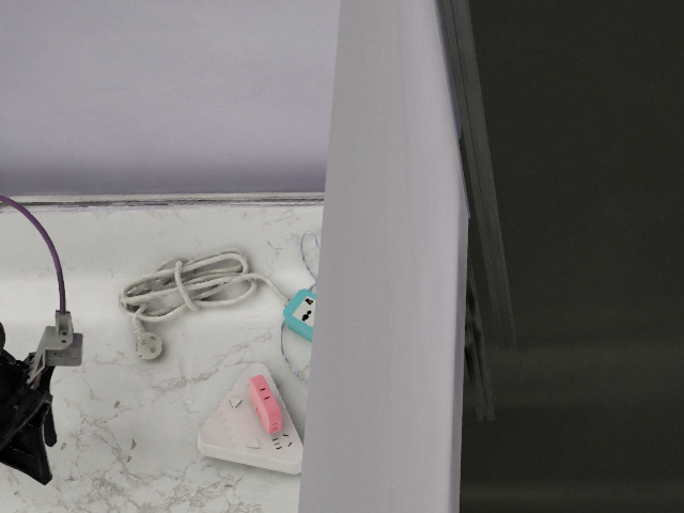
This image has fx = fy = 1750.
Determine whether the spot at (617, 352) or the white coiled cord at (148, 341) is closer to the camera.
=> the white coiled cord at (148, 341)
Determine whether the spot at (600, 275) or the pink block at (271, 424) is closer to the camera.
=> the pink block at (271, 424)
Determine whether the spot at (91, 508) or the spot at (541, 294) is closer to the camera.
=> the spot at (91, 508)
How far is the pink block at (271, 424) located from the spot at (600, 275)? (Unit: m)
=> 1.13 m
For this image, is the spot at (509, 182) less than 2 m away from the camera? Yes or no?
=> no
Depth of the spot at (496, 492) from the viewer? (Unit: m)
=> 2.94 m
